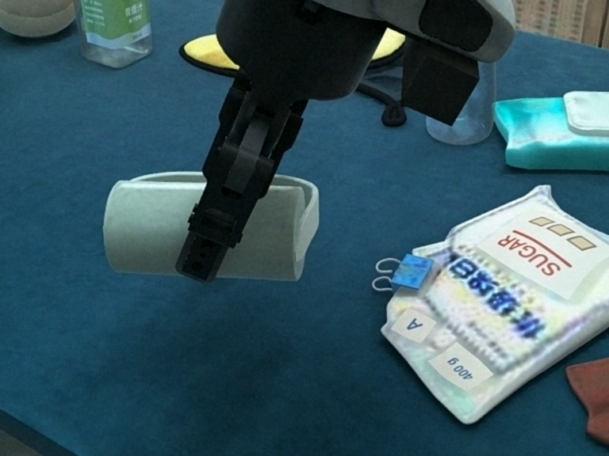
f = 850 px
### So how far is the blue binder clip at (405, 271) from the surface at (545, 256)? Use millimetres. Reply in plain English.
distance from the blue binder clip at (405, 271) to the surface at (545, 256) is roughly 91 millimetres

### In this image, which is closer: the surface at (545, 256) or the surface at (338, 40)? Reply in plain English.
Of the surface at (545, 256) and the surface at (338, 40), nearest the camera position is the surface at (338, 40).

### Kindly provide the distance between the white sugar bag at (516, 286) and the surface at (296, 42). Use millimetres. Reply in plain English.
The white sugar bag at (516, 286) and the surface at (296, 42) sit about 246 millimetres from each other.

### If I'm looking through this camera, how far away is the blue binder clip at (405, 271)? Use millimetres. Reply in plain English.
The camera is separated from the blue binder clip at (405, 271) by 556 millimetres.

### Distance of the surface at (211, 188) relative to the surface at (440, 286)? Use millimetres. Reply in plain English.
distance from the surface at (440, 286) to the surface at (211, 188) is roughly 216 millimetres

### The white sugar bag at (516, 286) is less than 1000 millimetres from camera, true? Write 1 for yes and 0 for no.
1

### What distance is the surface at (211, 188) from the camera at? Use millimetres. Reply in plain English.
Along the camera's viewing axis, the surface at (211, 188) is 386 millimetres out.

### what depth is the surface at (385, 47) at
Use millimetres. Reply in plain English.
The image puts the surface at (385, 47) at a depth of 850 millimetres.

